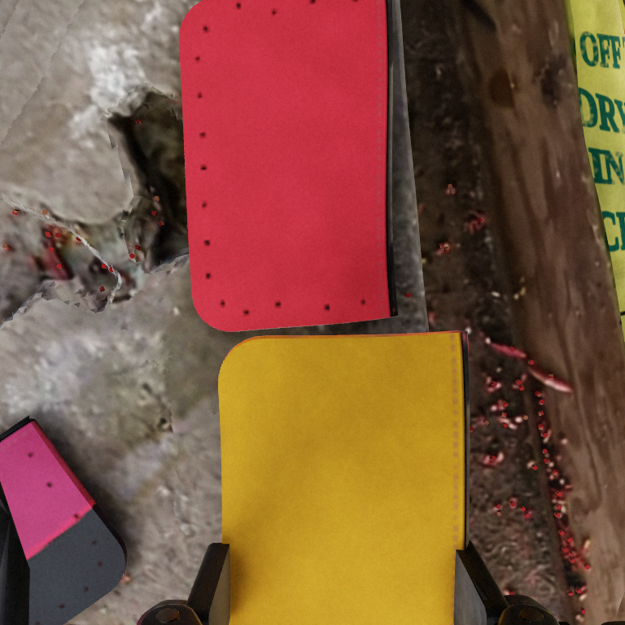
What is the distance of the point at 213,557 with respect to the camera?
16.0cm

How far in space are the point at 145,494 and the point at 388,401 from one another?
10.6 cm

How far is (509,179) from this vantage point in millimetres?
233

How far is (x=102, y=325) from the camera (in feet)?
0.682

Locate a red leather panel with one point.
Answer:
[272,116]

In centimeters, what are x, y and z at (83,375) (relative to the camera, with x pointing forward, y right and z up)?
(20.9, -8.3, -2.3)

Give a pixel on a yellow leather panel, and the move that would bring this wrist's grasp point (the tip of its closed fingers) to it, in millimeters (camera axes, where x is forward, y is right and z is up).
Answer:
(348,524), offset (-14, 2, 16)

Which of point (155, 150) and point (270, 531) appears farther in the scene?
point (155, 150)

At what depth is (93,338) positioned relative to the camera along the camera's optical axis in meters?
0.208

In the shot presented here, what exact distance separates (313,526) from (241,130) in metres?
0.129

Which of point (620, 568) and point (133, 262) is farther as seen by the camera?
point (620, 568)

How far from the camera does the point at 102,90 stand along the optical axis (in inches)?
7.95

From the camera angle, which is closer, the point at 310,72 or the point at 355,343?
the point at 355,343

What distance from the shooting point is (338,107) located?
19.5cm

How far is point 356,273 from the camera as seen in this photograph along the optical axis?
199mm

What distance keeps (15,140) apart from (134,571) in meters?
0.161

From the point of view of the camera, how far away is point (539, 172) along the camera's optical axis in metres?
0.235

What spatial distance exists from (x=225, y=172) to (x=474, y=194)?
0.332ft

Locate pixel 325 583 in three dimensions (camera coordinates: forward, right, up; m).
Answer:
(0.166, 0.004, -0.078)
